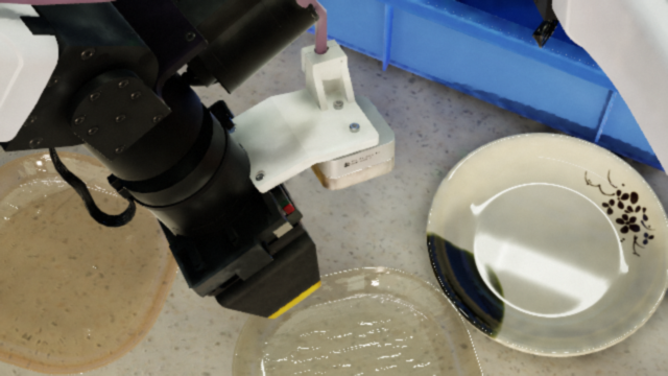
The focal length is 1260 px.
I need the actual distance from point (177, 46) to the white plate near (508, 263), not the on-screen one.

about 30.5 cm

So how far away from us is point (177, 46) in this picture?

about 55.5 cm

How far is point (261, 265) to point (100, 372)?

about 16.2 cm

